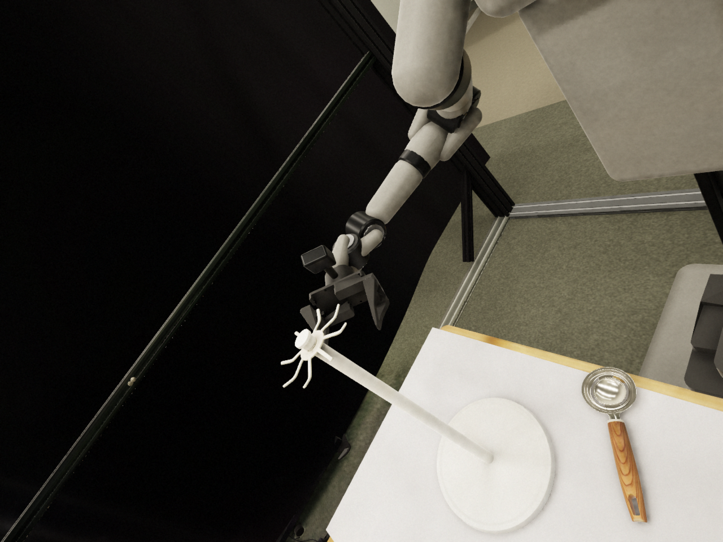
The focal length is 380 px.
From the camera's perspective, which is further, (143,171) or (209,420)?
(209,420)

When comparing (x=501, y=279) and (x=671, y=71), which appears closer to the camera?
(x=671, y=71)

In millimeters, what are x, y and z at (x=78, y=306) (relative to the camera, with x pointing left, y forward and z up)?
(916, 1236, -116)

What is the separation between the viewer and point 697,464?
1.543 ft

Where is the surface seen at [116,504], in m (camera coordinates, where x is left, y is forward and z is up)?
(0.862, 1.340, -0.820)

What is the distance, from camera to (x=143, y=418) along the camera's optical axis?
1325 millimetres

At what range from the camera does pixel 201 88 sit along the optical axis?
4.804 ft

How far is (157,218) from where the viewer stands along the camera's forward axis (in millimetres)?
1356

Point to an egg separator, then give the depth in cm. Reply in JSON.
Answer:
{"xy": [614, 389], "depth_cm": 57.9}

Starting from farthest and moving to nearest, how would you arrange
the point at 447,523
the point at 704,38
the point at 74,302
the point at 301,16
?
the point at 301,16
the point at 74,302
the point at 447,523
the point at 704,38

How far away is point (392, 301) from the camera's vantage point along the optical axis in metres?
1.98

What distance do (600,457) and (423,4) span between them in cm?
63.3

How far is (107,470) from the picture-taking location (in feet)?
4.28

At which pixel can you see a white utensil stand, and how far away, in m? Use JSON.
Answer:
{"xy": [486, 463], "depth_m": 0.646}

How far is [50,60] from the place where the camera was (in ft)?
3.91

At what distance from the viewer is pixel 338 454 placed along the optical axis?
1783mm

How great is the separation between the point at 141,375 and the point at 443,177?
1.75 m

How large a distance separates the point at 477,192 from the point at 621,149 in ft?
4.62

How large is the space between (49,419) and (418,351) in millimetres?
1386
